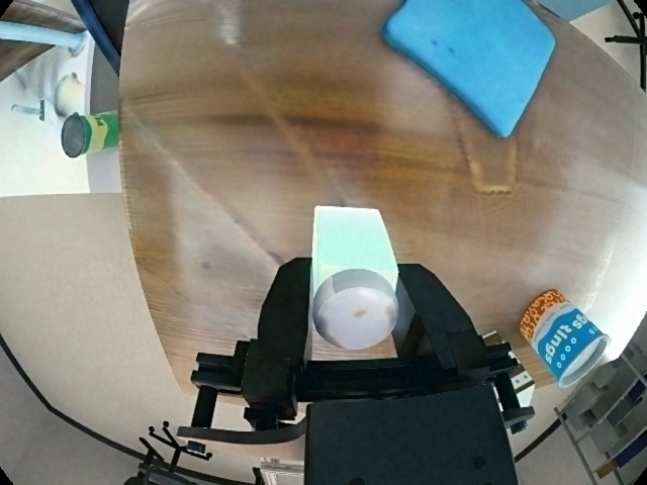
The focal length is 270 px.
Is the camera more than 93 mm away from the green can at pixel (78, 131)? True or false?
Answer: true
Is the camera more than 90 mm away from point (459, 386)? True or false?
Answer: false
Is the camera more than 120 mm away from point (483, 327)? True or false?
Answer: true
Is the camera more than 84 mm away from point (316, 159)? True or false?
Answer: true
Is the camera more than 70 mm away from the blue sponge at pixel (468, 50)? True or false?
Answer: true
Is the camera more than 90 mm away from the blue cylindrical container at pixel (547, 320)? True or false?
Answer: true
